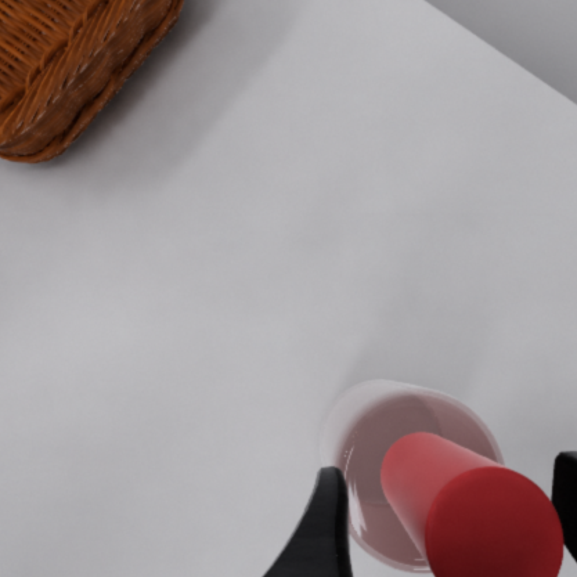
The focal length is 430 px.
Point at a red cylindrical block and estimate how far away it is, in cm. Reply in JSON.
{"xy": [440, 496], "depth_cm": 8.5}
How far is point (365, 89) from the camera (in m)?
0.263
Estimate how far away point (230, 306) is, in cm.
24.2
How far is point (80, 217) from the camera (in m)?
0.247
